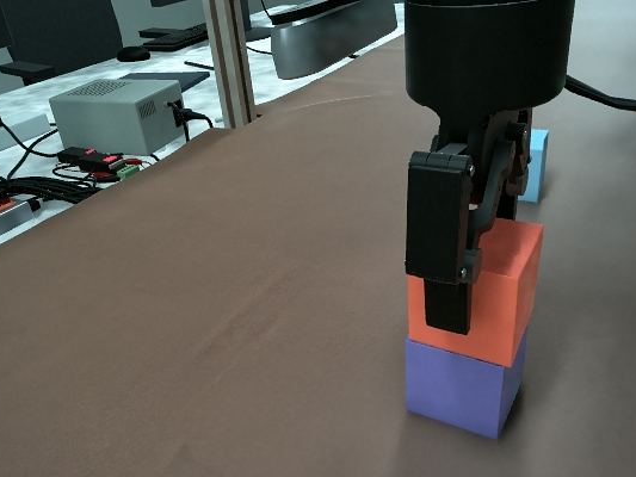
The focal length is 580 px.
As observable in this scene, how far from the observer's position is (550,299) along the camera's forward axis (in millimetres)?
473

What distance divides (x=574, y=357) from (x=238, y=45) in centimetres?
65.2

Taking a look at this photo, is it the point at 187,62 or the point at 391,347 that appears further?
the point at 187,62

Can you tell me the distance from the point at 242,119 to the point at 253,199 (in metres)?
0.252

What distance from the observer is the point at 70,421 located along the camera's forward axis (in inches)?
15.79

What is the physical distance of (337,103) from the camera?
99.1 centimetres

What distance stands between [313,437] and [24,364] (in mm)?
250

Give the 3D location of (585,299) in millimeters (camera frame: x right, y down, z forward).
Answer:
(214, 49, 469)

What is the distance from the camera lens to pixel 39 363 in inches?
18.09

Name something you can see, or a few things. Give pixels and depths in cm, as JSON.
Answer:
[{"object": "purple block", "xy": [487, 398], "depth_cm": 34.3}]

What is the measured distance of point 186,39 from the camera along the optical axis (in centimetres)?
162.2

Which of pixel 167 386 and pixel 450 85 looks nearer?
pixel 450 85

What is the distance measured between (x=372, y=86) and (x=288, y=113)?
20.4cm

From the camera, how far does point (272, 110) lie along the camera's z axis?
0.967 meters

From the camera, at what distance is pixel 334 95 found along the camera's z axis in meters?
1.037

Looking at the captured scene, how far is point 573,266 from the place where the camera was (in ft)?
1.675

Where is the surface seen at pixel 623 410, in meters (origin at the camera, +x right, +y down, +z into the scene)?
(0.192, 0.109, 0.369)

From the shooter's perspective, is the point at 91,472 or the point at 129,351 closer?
the point at 91,472
